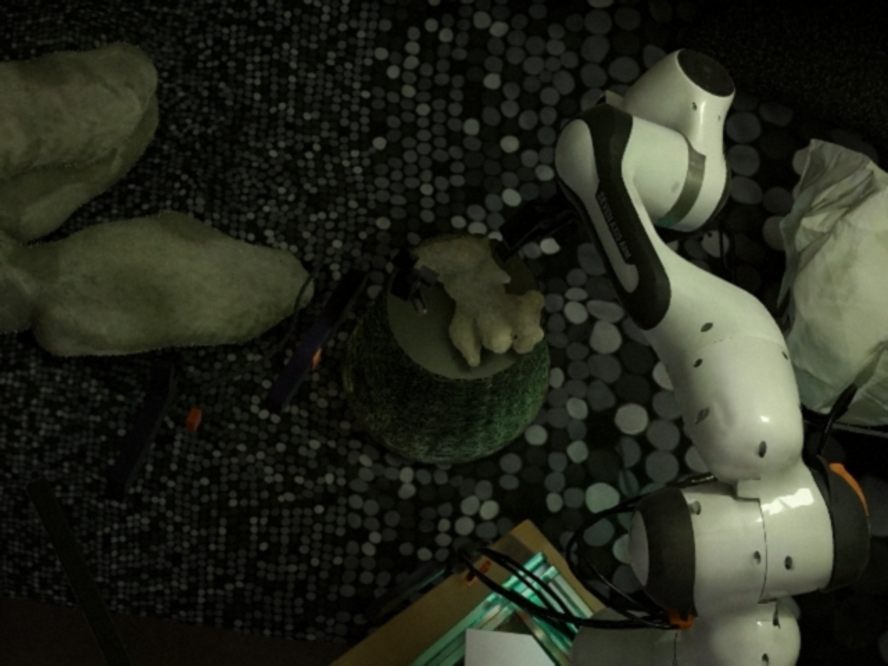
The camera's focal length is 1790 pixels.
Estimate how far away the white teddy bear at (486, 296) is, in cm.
209.8
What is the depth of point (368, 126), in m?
2.593
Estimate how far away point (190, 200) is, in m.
2.479
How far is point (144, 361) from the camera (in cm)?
240.4
